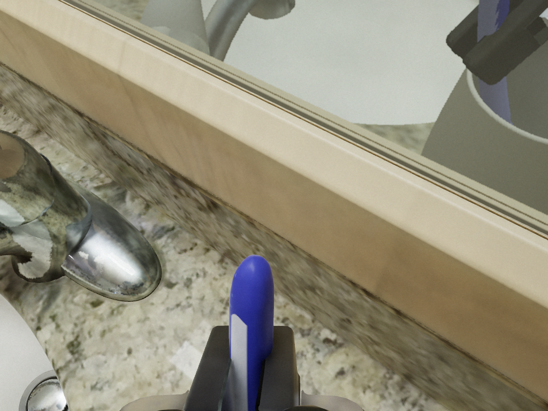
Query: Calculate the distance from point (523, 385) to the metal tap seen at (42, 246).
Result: It's about 9.9 inches.
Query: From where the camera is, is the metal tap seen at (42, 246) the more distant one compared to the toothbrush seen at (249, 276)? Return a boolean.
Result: True
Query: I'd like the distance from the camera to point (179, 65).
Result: Close to 5.9 inches.
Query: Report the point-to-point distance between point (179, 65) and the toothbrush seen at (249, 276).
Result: I get 4.2 inches.
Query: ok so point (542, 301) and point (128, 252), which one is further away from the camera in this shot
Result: It would be point (128, 252).
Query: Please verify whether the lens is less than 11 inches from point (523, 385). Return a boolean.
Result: True
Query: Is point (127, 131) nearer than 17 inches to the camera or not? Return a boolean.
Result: True
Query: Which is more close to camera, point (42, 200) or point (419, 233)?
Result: That would be point (419, 233).
